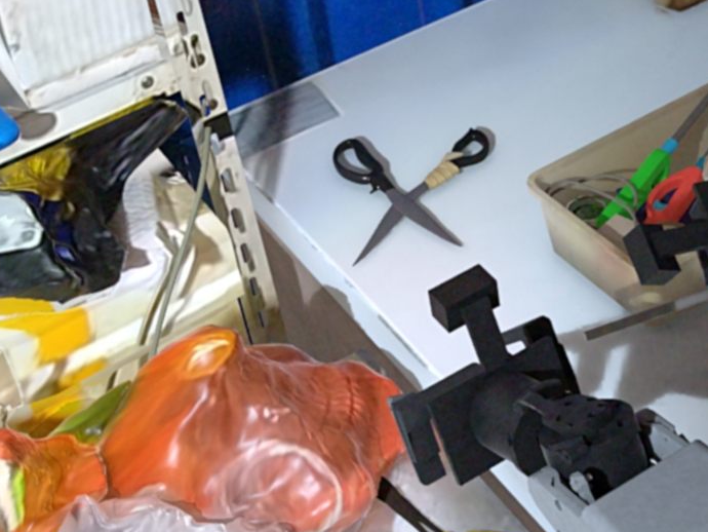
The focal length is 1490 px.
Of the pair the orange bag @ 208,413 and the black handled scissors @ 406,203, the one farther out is the black handled scissors.
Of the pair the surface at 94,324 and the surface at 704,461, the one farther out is the surface at 94,324.
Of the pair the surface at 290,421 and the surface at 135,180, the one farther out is the surface at 135,180.
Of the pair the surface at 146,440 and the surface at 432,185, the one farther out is the surface at 432,185.
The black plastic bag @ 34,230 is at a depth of 1.33m.
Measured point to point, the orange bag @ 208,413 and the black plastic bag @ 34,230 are 0.24m apart.
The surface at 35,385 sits 1.39m from the camera.
